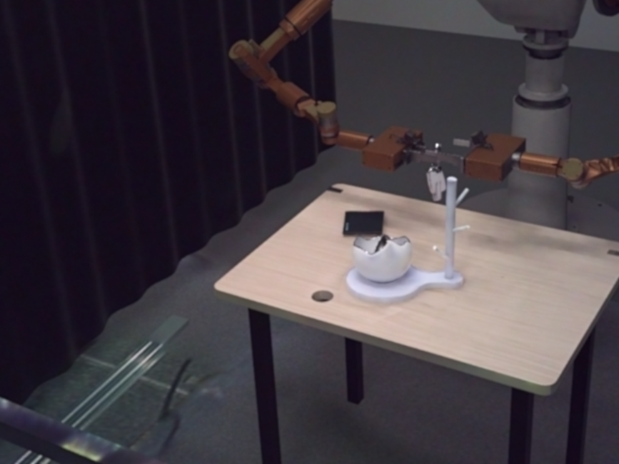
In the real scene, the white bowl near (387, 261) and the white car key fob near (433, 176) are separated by 0.3 meters, point to point.
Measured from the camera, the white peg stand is 2.2 meters away.
